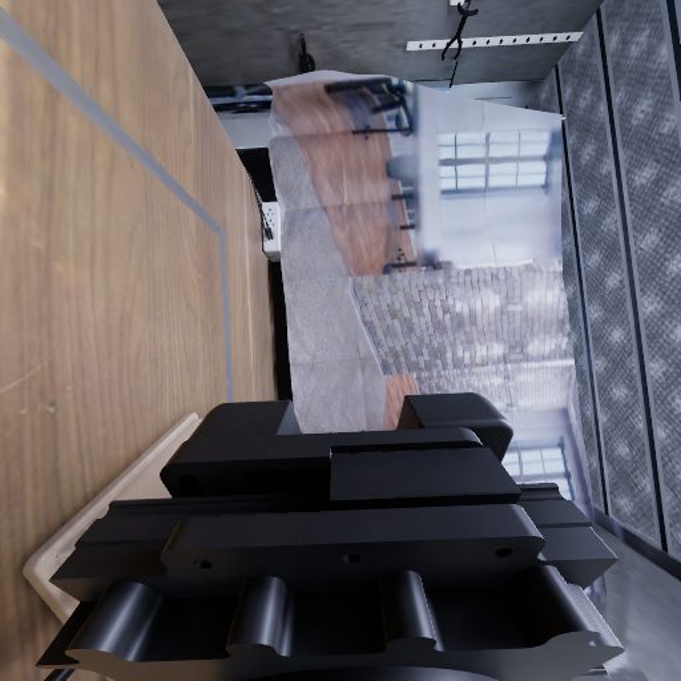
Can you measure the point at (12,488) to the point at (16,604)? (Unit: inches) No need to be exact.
3 in.
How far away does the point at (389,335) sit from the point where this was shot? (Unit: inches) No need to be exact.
23 in.
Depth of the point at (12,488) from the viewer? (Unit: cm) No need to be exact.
12 cm.
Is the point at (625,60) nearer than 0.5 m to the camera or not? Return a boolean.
False
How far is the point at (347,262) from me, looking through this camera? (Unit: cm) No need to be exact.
59 cm.
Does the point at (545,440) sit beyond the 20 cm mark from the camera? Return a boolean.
True
